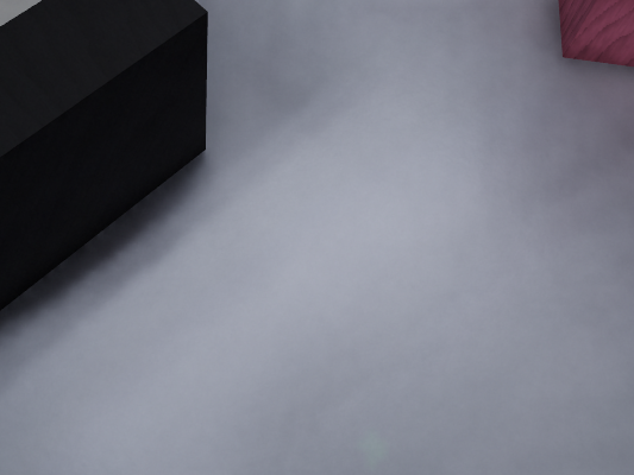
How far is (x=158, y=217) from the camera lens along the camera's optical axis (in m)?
0.195

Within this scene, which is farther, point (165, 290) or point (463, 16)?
point (463, 16)

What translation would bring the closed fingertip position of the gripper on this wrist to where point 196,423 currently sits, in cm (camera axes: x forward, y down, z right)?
(7.3, 2.7, -2.2)

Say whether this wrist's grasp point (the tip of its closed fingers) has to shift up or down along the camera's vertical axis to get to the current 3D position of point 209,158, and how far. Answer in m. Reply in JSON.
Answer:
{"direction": "up", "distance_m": 0.029}

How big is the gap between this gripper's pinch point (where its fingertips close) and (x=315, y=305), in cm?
8.7

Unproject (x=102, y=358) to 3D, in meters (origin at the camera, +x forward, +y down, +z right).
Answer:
(0.180, 0.025, -0.044)

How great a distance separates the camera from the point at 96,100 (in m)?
0.153

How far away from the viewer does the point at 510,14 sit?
0.234 meters

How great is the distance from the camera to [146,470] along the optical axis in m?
0.171

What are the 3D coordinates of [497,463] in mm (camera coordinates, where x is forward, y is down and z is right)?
(180, 46, 37)

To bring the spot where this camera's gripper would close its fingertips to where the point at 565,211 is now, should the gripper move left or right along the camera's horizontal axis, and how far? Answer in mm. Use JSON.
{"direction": "right", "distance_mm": 60}

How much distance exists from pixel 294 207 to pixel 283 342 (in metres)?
0.033

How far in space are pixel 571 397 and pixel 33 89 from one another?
124mm

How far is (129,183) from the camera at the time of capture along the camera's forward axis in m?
0.186

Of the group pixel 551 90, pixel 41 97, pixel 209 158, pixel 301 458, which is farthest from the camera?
pixel 551 90

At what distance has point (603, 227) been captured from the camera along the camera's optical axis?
0.208 metres

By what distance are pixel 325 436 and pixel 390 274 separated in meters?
0.039

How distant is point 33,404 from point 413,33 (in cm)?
12.9

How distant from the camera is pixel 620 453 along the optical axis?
0.605 feet

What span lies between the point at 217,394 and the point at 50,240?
0.149 ft

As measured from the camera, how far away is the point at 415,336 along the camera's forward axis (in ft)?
0.625

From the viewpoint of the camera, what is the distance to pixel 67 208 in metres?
0.172

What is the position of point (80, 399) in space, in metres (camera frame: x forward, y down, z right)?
(0.176, 0.032, -0.047)

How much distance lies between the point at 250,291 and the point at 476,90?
0.260 ft

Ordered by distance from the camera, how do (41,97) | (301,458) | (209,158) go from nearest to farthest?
(41,97), (301,458), (209,158)

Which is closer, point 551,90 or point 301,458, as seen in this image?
point 301,458
